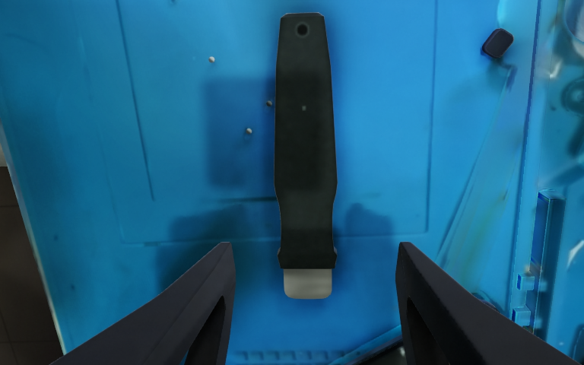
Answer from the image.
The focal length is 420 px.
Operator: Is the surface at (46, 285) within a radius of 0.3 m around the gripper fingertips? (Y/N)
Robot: Y.
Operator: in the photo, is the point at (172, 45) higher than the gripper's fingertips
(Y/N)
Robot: Y.
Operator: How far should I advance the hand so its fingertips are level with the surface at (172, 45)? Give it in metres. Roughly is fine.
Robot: 0.08 m.
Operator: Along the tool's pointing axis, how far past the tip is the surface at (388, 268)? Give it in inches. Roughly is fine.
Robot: 2 in.
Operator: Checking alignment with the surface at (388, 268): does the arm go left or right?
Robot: Right.
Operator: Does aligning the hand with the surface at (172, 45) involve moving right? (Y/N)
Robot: N.
